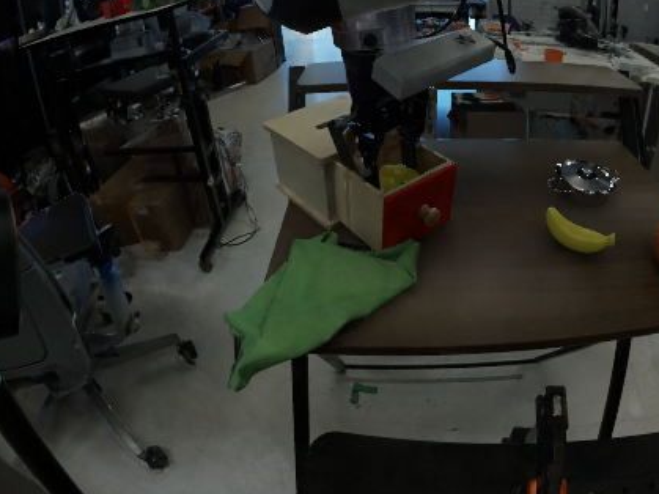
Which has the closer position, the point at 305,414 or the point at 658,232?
the point at 658,232

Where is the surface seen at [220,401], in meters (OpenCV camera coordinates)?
(-0.304, 0.448, 1.105)

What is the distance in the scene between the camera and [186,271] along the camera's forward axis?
1540 mm

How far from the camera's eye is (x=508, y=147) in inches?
26.76

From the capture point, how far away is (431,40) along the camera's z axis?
343mm

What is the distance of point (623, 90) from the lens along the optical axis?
557 mm

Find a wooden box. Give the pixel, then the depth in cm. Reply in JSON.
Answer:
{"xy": [389, 213], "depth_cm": 44.1}

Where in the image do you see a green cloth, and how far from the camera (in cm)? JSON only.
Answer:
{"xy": [332, 282], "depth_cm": 44.3}

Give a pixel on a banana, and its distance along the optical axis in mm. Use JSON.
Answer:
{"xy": [587, 238], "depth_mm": 442}

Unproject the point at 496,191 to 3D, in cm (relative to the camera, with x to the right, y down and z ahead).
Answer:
(24.9, -7.9, 58.0)

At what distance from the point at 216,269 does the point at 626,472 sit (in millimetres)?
1464

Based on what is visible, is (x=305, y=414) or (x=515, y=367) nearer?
(x=305, y=414)

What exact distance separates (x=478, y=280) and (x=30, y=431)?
0.434m

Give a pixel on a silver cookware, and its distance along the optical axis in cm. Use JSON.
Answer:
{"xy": [573, 175], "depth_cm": 53.8}

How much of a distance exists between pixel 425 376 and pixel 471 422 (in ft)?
0.630

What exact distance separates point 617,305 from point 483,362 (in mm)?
775

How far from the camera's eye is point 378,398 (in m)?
1.088

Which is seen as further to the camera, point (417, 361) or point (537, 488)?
point (417, 361)

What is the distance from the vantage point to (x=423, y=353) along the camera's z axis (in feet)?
1.307

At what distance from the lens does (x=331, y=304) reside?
42.3 centimetres

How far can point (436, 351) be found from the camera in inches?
15.56
